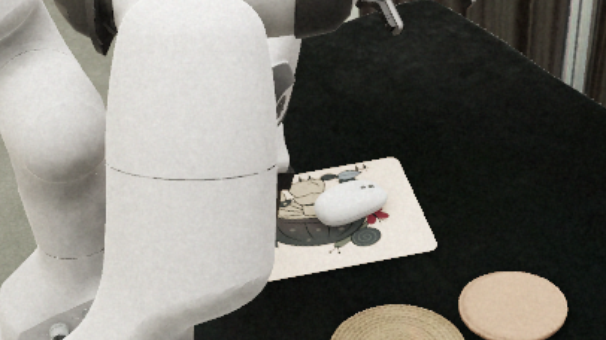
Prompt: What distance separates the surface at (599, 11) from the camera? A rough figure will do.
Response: 2.0 meters

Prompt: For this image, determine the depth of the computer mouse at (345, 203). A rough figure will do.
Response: 1.3 meters

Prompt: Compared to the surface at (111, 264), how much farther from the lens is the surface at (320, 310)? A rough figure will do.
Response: 0.6 meters

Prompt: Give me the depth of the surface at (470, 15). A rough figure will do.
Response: 2.1 meters

